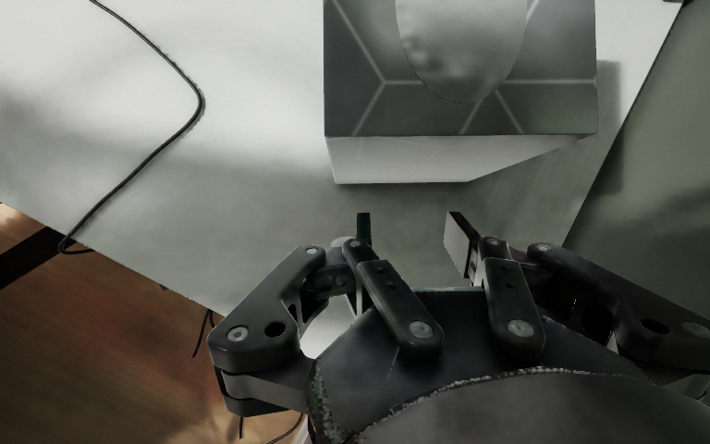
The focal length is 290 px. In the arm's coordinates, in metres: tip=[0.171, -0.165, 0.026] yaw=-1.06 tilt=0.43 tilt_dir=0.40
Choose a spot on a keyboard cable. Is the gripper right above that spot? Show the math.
Keyboard cable: at (175, 136)
Going straight down, the gripper lands at: (387, 226)
Offset right in the picture ≈ -0.177 m
Offset up in the picture ≈ 0.077 m
Picture right, in the arm's axes = (cos(yaw), sin(yaw)) = (cos(-1.06), sin(-1.06)) = (0.489, -0.872)
Picture up, in the arm's axes = (-sin(yaw), cos(yaw)) = (0.872, 0.489)
Move = offset right × picture right + offset up × picture up = -0.177 × (0.489, -0.872) + 0.077 × (0.872, 0.489) = (-0.019, 0.192) m
New position = tip + move = (0.171, -0.165) + (-0.019, 0.192) = (0.152, 0.027) m
Length of the move = √((-0.019)² + 0.192²) = 0.193 m
Lined up (within 0.02 m)? 0.193 ≥ 0.02, so no
